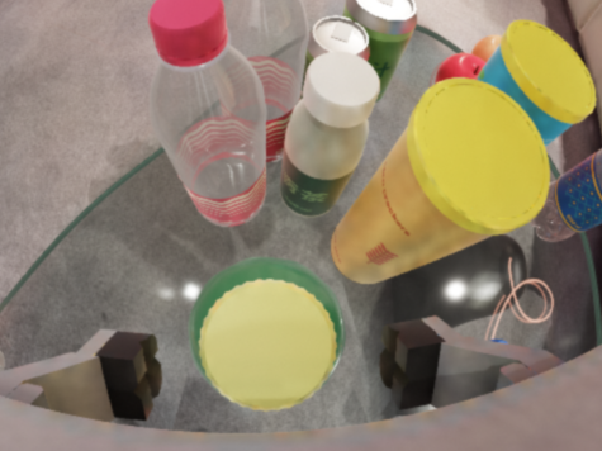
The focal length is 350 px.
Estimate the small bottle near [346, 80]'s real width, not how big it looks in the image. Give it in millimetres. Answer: 50
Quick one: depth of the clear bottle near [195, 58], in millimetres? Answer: 130
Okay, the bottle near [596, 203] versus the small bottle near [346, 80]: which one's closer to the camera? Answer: small bottle
